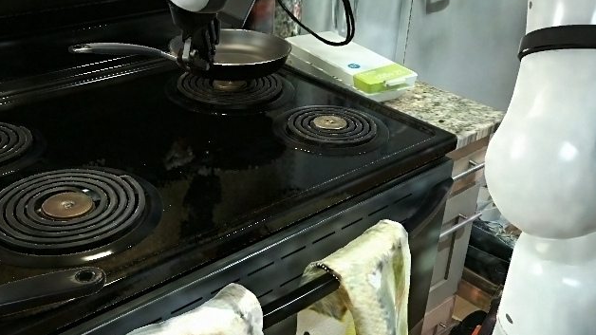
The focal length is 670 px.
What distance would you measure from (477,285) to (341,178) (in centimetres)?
70.1

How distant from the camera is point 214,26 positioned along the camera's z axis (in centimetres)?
106.0

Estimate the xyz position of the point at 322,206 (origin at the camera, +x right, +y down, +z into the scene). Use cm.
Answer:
(3.3, 5.3, 90.7)

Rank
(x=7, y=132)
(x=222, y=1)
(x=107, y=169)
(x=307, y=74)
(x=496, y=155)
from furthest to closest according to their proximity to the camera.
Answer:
1. (x=307, y=74)
2. (x=7, y=132)
3. (x=107, y=169)
4. (x=222, y=1)
5. (x=496, y=155)

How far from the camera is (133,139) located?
103.1 cm

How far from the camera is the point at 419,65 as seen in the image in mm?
2171

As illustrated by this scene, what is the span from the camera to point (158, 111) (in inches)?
44.51

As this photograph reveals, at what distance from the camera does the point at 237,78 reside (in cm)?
109.4

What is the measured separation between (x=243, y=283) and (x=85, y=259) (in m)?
0.201

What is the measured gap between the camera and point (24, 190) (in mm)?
855

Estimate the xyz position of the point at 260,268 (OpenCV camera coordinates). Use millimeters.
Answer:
(-48, 130, 860)

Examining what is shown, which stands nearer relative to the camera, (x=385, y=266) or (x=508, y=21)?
(x=385, y=266)

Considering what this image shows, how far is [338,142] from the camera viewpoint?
103.1 centimetres

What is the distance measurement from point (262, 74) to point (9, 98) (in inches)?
17.09

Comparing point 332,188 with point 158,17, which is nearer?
point 332,188

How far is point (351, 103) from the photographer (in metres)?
1.203

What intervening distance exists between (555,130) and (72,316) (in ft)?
1.641
